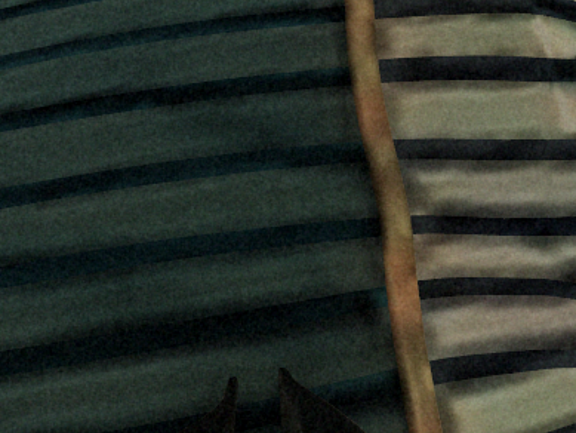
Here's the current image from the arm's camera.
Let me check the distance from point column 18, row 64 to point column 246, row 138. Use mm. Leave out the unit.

95

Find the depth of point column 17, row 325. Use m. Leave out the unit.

0.162

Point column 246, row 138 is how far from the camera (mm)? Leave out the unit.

178

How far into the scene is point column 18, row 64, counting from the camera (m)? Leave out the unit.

0.196

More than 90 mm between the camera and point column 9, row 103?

yes

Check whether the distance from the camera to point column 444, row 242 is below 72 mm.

no

